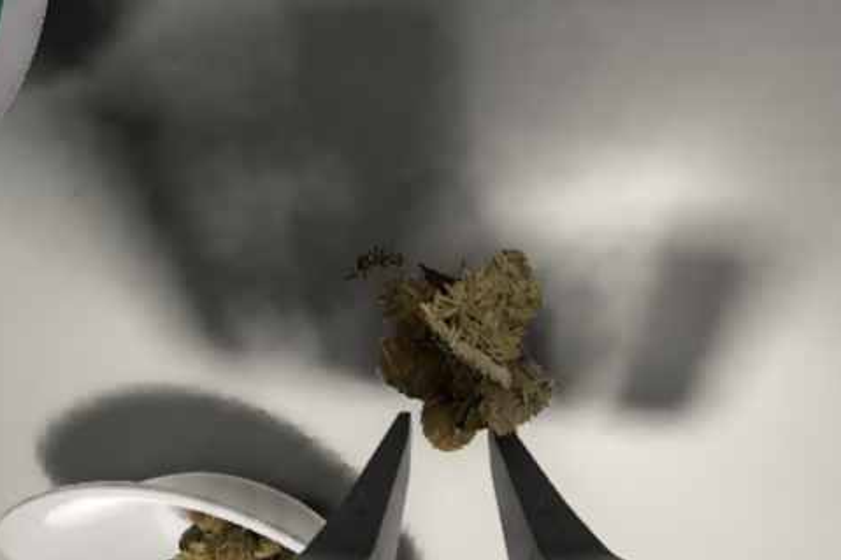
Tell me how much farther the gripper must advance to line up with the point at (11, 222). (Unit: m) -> ~0.034 meters
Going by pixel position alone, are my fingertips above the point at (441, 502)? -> yes
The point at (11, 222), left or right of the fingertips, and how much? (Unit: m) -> 0.154 meters left
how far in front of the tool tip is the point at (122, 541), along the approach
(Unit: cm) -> ~2.3 centimeters
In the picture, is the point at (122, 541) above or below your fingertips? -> below
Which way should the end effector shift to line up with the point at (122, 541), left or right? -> left
